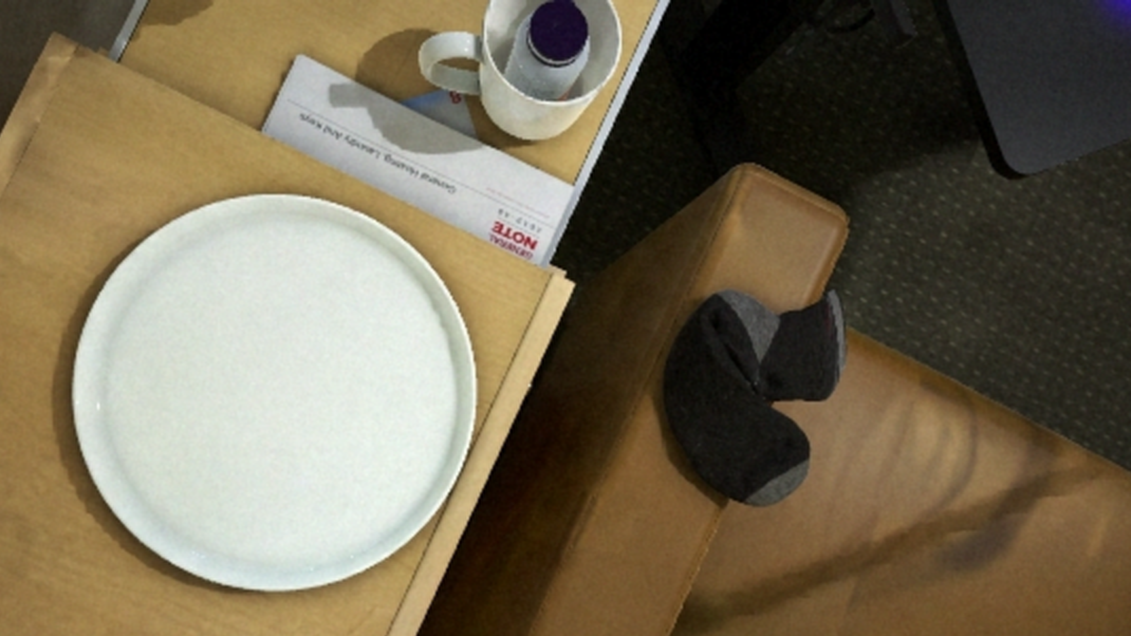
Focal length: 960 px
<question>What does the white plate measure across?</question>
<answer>26.4 centimeters</answer>
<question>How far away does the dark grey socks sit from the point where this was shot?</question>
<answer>68.9 centimeters</answer>
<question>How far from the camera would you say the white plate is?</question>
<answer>64.7 centimeters</answer>
